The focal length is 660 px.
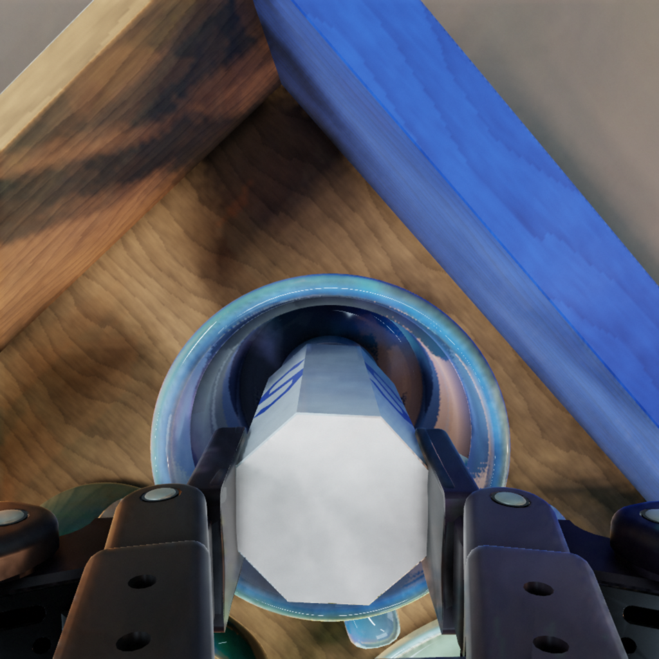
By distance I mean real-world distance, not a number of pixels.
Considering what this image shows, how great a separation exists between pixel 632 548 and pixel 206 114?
13.4cm

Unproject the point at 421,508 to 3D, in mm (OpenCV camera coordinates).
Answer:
(16, 30, 112)

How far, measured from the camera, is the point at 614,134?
0.668ft

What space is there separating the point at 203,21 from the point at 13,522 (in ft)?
0.28

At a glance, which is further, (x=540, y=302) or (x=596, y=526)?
(x=596, y=526)

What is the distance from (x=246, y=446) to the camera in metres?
0.12

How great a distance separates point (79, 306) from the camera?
0.21m

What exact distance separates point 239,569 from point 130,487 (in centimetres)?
10.4

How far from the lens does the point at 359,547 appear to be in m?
0.11

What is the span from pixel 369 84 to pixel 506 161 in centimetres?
2.3

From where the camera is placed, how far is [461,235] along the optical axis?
12.6cm

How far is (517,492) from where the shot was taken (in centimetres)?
9.0

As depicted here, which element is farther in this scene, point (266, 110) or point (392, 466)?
point (266, 110)

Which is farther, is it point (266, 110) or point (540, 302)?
point (266, 110)

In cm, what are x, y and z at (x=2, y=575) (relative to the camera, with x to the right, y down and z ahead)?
(-3.7, 2.8, 7.5)

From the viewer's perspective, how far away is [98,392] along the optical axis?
0.690 ft

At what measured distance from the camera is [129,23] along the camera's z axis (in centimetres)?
9.6
